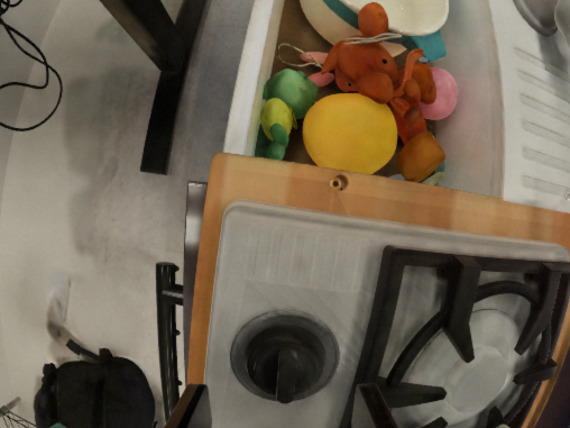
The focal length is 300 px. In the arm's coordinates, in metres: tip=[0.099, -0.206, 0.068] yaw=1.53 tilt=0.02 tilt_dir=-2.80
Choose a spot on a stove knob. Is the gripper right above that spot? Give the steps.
Stove knob: pixel (294, 358)
Going straight down, the gripper lands at: (281, 385)
Gap right in the picture: about 0.005 m
Gap up in the picture: about 0.011 m
Picture right, in the arm's axes = (cos(yaw), sin(yaw)) = (cos(1.53), sin(1.53)) = (0.041, 0.999)
Picture up, in the arm's axes = (-sin(yaw), cos(yaw)) = (-0.999, 0.041)
Move = gap right * picture right + gap up * picture up = 0.005 * (0.041, 0.999) + 0.011 * (-0.999, 0.041) = (-0.011, 0.005) m
New position = tip + move = (0.099, -0.206) + (-0.011, 0.005) = (0.088, -0.201) m
Length of the move = sqrt((-0.011)^2 + 0.005^2) = 0.012 m
Lined up (within 0.02 m)? 0.012 < 0.02, so yes
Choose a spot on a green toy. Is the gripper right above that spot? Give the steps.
Green toy: pixel (275, 126)
Going straight down, the gripper lands at: (281, 385)
Gap right in the picture: about -0.004 m
Gap up in the picture: about 0.119 m
Picture right, in the arm's axes = (cos(yaw), sin(yaw)) = (cos(1.53), sin(1.53)) = (0.041, 0.999)
Picture up, in the arm's axes = (-sin(yaw), cos(yaw)) = (-0.999, 0.041)
Move = gap right * picture right + gap up * picture up = -0.004 * (0.041, 0.999) + 0.119 * (-0.999, 0.041) = (-0.119, 0.001) m
New position = tip + move = (0.099, -0.206) + (-0.119, 0.001) = (-0.020, -0.205) m
Length of the move = sqrt((-0.119)^2 + 0.001^2) = 0.119 m
Lined up (within 0.02 m)? 0.119 >= 0.02, so no
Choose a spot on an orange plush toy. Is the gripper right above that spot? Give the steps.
Orange plush toy: pixel (376, 74)
Going straight down, the gripper lands at: (281, 385)
Gap right in the picture: about 0.058 m
Gap up in the picture: about 0.149 m
Picture right, in the arm's axes = (cos(yaw), sin(yaw)) = (cos(1.53), sin(1.53)) = (0.041, 0.999)
Picture up, in the arm's axes = (-sin(yaw), cos(yaw)) = (-0.999, 0.041)
Move = gap right * picture right + gap up * picture up = 0.058 * (0.041, 0.999) + 0.149 * (-0.999, 0.041) = (-0.146, 0.064) m
New position = tip + move = (0.099, -0.206) + (-0.146, 0.064) = (-0.047, -0.142) m
Length of the move = sqrt((-0.146)^2 + 0.064^2) = 0.159 m
Lined up (within 0.02 m)? 0.159 >= 0.02, so no
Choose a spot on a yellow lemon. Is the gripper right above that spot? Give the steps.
Yellow lemon: pixel (356, 128)
Going straight down, the gripper lands at: (281, 385)
Gap right in the picture: about 0.043 m
Gap up in the picture: about 0.115 m
Picture right, in the arm's axes = (cos(yaw), sin(yaw)) = (cos(1.53), sin(1.53)) = (0.041, 0.999)
Picture up, in the arm's axes = (-sin(yaw), cos(yaw)) = (-0.999, 0.041)
Move = gap right * picture right + gap up * picture up = 0.043 * (0.041, 0.999) + 0.115 * (-0.999, 0.041) = (-0.113, 0.048) m
New position = tip + move = (0.099, -0.206) + (-0.113, 0.048) = (-0.014, -0.158) m
Length of the move = sqrt((-0.113)^2 + 0.048^2) = 0.123 m
Lined up (within 0.02 m)? 0.123 >= 0.02, so no
